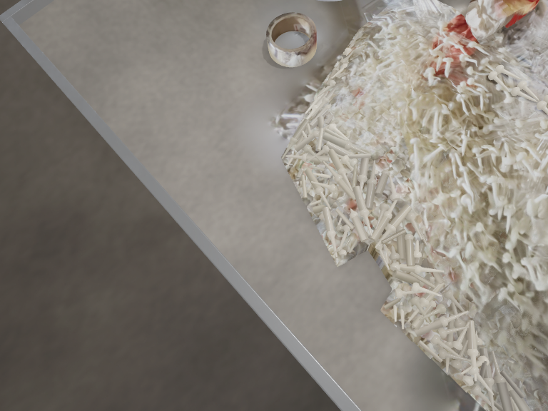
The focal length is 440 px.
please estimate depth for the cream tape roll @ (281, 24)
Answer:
I'd estimate 0.870 metres.
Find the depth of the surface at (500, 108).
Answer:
The depth is 0.779 metres.
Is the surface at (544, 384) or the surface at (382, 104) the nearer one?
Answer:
The surface at (544, 384), it seems.
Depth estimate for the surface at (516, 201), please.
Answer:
It's 0.704 metres away.
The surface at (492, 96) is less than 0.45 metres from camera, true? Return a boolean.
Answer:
false
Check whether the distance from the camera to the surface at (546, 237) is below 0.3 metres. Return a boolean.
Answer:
false
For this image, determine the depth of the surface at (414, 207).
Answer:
I'd say 0.697 metres.
